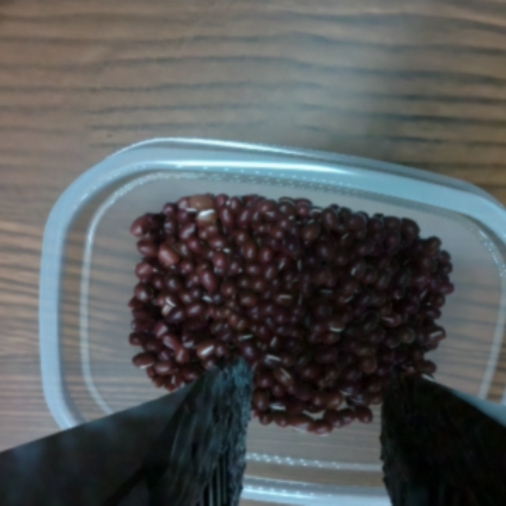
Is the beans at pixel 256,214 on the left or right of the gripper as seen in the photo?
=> Left
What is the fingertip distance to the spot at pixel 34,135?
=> 18 centimeters
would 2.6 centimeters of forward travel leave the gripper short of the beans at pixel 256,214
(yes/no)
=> Yes
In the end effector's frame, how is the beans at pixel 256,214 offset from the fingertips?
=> Left: 2 centimeters, up: 4 centimeters and forward: 5 centimeters
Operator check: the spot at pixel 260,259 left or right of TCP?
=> Left
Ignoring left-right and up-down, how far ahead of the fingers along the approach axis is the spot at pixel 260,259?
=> 6 centimeters
